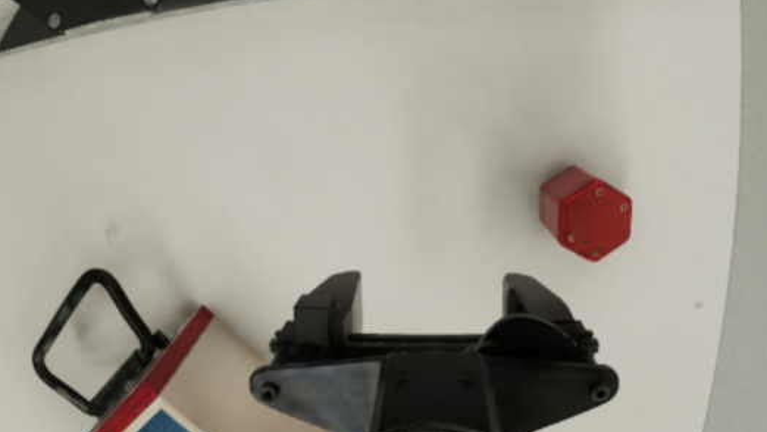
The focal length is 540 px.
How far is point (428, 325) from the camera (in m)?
0.306
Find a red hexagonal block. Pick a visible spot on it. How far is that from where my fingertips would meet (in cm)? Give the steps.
Where the fingertips would meet: at (433, 302), depth ≈ 20.1 cm
Red hexagonal block: at (589, 202), depth ≈ 25.3 cm
Ahead = object depth - fingertip depth = 25.3 - 20.1 = 5.2 cm
Right of the fingertips ≈ 7.5 cm
Down from the fingertips ≈ -3.5 cm
Straight-line distance = √(ahead² + right² + down²) = √(5.2² + 7.5² + (-3.5)²) = 9.8 cm
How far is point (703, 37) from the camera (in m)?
0.283
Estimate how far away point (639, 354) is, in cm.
31.9
